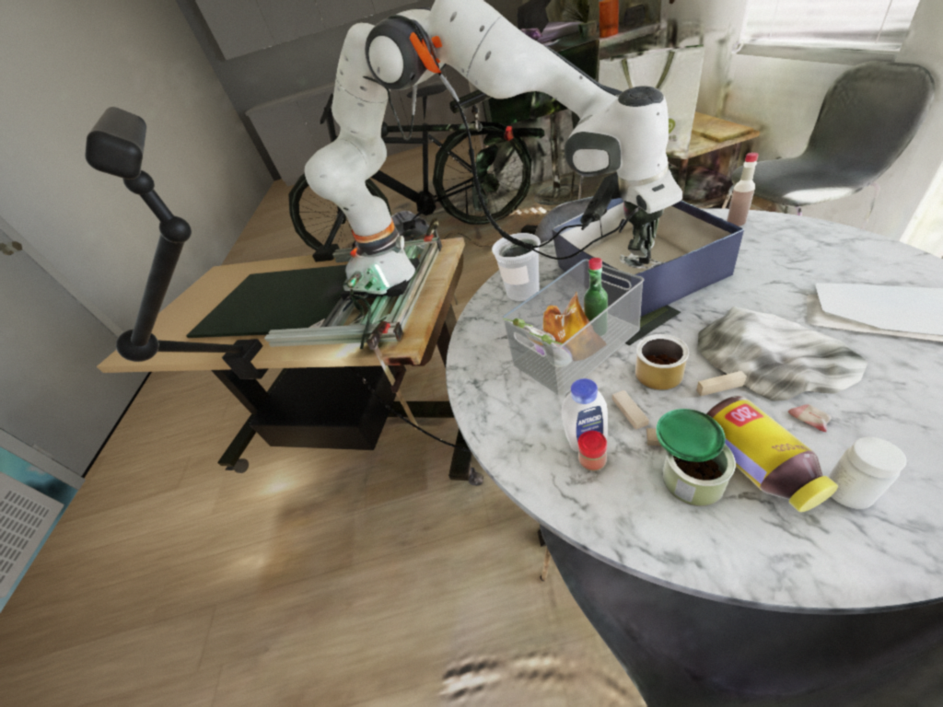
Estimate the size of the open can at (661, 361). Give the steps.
Real size ≈ 10.6 cm
Opposite edges: (660, 391), (663, 334)
Size in pixels = √((663 − 660)² + (391 − 334)²) = 57 px
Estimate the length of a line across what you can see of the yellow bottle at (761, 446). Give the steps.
Real size ≈ 8.2 cm
Opposite edges: (742, 472), (779, 425)
Size in pixels = √((779 − 742)² + (472 − 425)²) = 60 px
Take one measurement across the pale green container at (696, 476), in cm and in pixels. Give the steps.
Real size ≈ 9.4 cm
Opposite edges: (664, 481), (733, 472)
Size in pixels = √((733 − 664)² + (481 − 472)²) = 70 px
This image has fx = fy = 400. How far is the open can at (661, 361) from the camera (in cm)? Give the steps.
Distance = focal length × real size ÷ size in pixels = 400 × 10.6 ÷ 57 = 74.4 cm
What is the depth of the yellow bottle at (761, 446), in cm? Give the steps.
Distance = focal length × real size ÷ size in pixels = 400 × 8.2 ÷ 60 = 54.7 cm
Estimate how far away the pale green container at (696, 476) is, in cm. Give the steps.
Distance = focal length × real size ÷ size in pixels = 400 × 9.4 ÷ 70 = 53.7 cm
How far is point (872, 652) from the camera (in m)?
0.51
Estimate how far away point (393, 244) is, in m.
1.11
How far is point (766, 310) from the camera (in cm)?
80.8
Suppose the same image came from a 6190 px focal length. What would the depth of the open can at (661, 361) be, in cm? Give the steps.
Distance = focal length × real size ÷ size in pixels = 6190 × 10.6 ÷ 57 = 1151.1 cm
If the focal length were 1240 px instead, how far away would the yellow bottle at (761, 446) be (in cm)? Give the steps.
Distance = focal length × real size ÷ size in pixels = 1240 × 8.2 ÷ 60 = 169.5 cm
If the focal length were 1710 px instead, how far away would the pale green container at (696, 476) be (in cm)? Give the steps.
Distance = focal length × real size ÷ size in pixels = 1710 × 9.4 ÷ 70 = 229.6 cm
